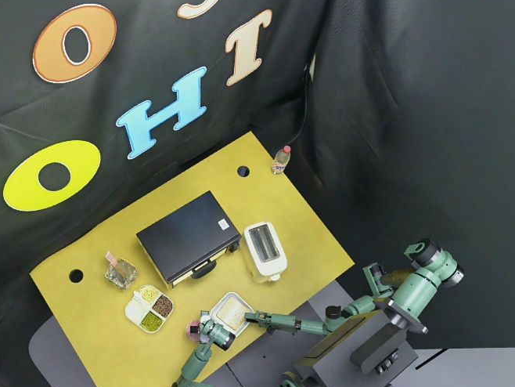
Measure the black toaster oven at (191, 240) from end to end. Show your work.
Physical size ≈ 35.6 cm
Endpoints: (153, 264), (229, 218)
Size in the image = √((229 − 153)² + (264 − 218)²) = 89 px
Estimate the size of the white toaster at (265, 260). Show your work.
Physical size ≈ 24.3 cm
Endpoints: (251, 225), (274, 280)
Size in the image = √((274 − 251)² + (280 − 225)²) = 60 px
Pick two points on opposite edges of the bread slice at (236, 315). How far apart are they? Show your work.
Physical size ≈ 11.1 cm
Endpoints: (223, 305), (244, 321)
Size in the image = √((244 − 223)² + (321 − 305)²) = 26 px
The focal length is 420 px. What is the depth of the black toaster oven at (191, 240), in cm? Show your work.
Distance = focal length × physical size ÷ size in the image = 420 × 35.6 ÷ 89 = 168.0 cm
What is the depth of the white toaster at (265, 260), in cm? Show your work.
Distance = focal length × physical size ÷ size in the image = 420 × 24.3 ÷ 60 = 170.1 cm
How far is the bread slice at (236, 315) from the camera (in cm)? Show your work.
Distance = focal length × physical size ÷ size in the image = 420 × 11.1 ÷ 26 = 179.3 cm
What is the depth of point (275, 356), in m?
2.116
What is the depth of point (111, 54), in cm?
106.9
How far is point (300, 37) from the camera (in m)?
1.795
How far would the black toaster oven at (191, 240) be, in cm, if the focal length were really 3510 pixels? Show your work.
Distance = focal length × physical size ÷ size in the image = 3510 × 35.6 ÷ 89 = 1404.0 cm
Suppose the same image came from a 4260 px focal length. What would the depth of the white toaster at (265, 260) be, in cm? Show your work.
Distance = focal length × physical size ÷ size in the image = 4260 × 24.3 ÷ 60 = 1725.3 cm
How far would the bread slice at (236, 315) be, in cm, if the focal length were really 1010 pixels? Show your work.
Distance = focal length × physical size ÷ size in the image = 1010 × 11.1 ÷ 26 = 431.2 cm
